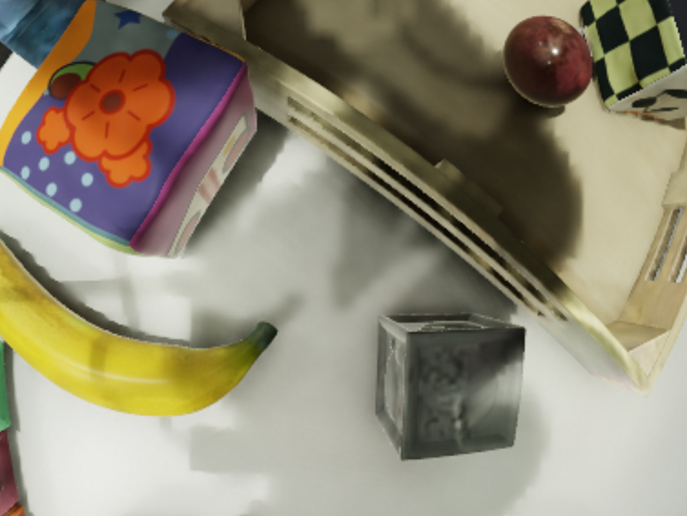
> Guess how far the colourful picture cube near x=90, y=121 is from the lens. Use m. Reply in plain English.
The distance between the lens and the colourful picture cube near x=90, y=121 is 0.116m.
> Guess how far the patterned block near x=655, y=57 is from the lens. Use m. Reply in plain English.
The distance between the lens and the patterned block near x=655, y=57 is 0.167m.
> Guess how far the dark grey block near x=458, y=365 is from the lens. Use m. Reply in plain English.
The distance between the lens and the dark grey block near x=458, y=365 is 0.158m.
